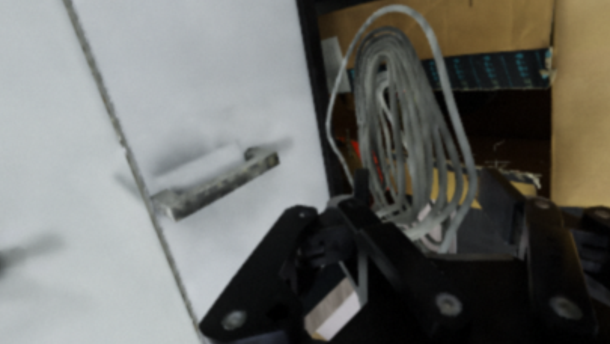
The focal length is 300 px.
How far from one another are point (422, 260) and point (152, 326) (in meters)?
0.24

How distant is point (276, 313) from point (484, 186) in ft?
0.39

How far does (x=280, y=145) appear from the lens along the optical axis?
297 mm

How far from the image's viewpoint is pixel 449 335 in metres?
0.06

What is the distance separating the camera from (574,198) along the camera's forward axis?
272 millimetres

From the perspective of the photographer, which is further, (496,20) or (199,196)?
(496,20)

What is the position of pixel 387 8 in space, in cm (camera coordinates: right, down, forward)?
(4.7, -9.0, 15.1)

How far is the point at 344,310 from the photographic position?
1775 millimetres

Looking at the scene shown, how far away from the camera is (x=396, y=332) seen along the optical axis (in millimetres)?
71

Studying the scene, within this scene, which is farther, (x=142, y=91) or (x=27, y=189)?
(x=142, y=91)

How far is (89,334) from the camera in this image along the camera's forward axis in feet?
0.77

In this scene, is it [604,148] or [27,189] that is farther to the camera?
[604,148]

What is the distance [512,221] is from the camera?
0.383 ft

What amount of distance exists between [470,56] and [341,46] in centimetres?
19.0

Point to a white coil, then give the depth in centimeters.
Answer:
[402,58], 13.1 centimeters

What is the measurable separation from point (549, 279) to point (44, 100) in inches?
9.54

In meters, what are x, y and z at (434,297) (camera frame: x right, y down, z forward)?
(0.031, 0.028, 0.070)

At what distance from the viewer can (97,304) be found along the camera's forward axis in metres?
0.23
